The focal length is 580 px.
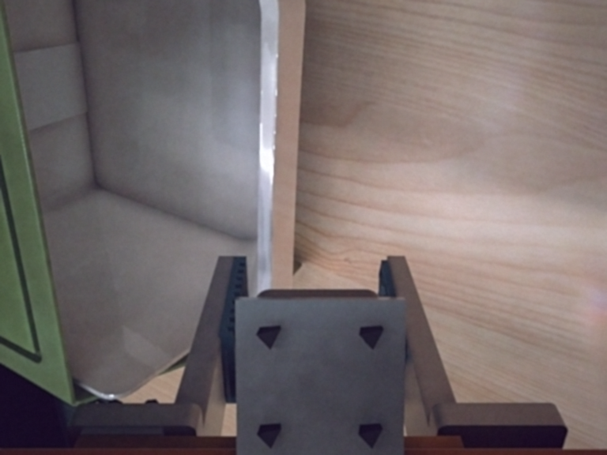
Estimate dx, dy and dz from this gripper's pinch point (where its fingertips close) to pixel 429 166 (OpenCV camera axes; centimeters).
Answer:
(4.8, -4.4, 4.1)

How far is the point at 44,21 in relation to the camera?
0.884 feet

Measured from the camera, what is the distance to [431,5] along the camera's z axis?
0.208 metres

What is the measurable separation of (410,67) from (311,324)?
0.155 meters

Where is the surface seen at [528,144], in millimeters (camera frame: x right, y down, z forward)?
(81, -30, 210)

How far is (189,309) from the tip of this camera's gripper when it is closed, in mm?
65

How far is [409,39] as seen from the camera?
0.712ft

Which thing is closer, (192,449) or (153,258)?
(192,449)

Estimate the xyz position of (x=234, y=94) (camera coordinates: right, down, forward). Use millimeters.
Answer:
(-30, -58, 252)

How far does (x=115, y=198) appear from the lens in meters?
0.313

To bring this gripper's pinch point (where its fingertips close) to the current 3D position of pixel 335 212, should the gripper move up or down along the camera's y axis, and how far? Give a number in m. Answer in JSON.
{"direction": "up", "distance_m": 0.026}

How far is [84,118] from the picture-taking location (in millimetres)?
305

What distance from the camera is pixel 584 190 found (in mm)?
206

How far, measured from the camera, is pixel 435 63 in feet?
0.708

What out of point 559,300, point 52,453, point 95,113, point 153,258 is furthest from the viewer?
point 95,113

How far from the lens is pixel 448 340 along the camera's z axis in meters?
0.260

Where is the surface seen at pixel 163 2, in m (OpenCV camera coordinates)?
(-0.061, -0.098, 0.253)

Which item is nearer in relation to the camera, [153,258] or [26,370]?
[26,370]

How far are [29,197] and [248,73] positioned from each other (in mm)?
115

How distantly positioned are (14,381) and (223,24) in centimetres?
174.3

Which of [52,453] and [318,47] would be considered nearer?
[52,453]

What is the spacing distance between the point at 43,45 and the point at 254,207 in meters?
0.125

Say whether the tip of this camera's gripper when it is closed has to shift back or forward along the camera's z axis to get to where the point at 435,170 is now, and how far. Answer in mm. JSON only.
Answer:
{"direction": "forward", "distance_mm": 40}

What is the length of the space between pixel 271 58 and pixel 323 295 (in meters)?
0.096

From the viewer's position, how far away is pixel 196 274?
0.835 feet

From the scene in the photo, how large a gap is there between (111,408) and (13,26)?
8.14 inches

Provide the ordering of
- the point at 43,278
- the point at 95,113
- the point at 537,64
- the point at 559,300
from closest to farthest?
1. the point at 43,278
2. the point at 537,64
3. the point at 559,300
4. the point at 95,113
